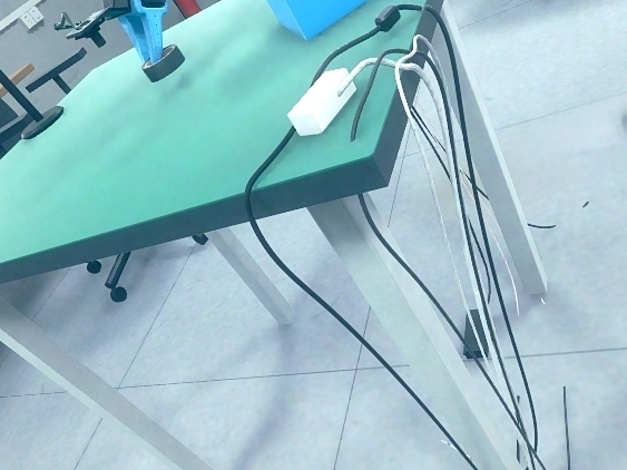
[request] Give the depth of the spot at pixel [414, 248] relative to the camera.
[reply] About 143.2 cm
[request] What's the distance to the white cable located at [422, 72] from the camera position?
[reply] About 42.4 cm
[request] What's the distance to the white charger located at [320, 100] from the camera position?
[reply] About 39.8 cm
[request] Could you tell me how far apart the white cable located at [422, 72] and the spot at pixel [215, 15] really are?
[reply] About 60.4 cm
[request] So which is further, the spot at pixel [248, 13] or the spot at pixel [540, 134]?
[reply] The spot at pixel [540, 134]
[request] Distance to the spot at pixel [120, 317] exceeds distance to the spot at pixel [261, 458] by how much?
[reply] About 74.5 cm
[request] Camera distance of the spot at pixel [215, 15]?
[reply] About 92.3 cm
